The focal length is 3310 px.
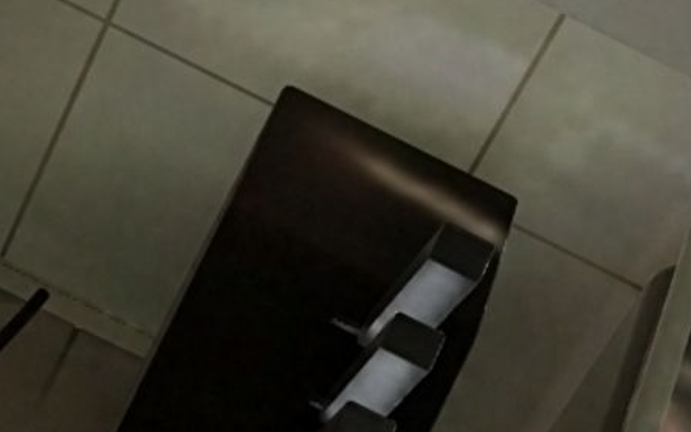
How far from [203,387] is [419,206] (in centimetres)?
11.6

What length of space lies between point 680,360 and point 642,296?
63 mm

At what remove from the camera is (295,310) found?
1.170m

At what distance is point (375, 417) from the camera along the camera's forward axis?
41.91 inches

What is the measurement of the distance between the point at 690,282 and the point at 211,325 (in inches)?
7.64

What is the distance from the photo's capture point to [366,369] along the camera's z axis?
107.6 cm

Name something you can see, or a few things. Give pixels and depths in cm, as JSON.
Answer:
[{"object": "knife", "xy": [459, 273], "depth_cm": 103.4}]

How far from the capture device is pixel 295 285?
3.838ft

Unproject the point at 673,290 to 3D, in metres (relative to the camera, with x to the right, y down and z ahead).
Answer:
(0.123, 0.028, 1.244)

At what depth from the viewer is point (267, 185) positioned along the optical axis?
1192 mm

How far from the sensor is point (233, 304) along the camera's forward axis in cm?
116.8

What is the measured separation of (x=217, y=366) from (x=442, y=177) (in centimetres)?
13.4

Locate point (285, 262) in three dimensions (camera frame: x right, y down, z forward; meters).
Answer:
(-0.021, 0.016, 1.170)

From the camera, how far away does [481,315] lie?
3.888ft

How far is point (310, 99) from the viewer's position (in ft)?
4.107
